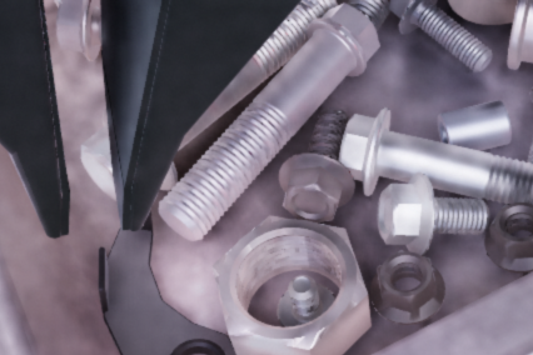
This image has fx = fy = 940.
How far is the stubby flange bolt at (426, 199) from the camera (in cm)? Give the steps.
Real size ≈ 1.2 cm
Edge pixels: (416, 173), (439, 233)
Apparent size = sqrt((439 - 416)^2 + (233 - 173)^2) = 64 px
Distance from the camera = focal length * real size / apparent size = 940 * 1.2 / 64 = 17.6 cm
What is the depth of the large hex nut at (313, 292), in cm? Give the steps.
Real size ≈ 2.4 cm
Edge pixels: (224, 315), (362, 280)
Apparent size = sqrt((362 - 224)^2 + (315 - 280)^2) = 142 px
Distance from the camera = focal length * real size / apparent size = 940 * 2.4 / 142 = 15.9 cm
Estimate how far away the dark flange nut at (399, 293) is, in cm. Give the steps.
Real size ≈ 1.4 cm
Edge pixels: (377, 311), (435, 268)
Apparent size = sqrt((435 - 377)^2 + (311 - 268)^2) = 72 px
Distance from the camera = focal length * real size / apparent size = 940 * 1.4 / 72 = 18.3 cm
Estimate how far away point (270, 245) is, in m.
0.170
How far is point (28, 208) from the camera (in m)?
0.176
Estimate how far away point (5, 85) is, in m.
0.106
